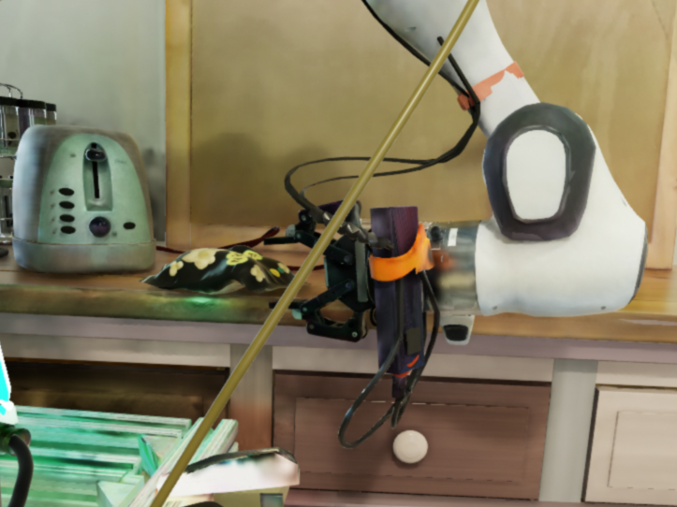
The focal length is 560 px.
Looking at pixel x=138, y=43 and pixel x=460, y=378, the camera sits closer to pixel x=460, y=378.
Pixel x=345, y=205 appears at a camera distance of 227 millimeters.
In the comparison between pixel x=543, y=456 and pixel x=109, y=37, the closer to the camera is pixel x=543, y=456.
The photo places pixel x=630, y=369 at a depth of 666 millimeters.
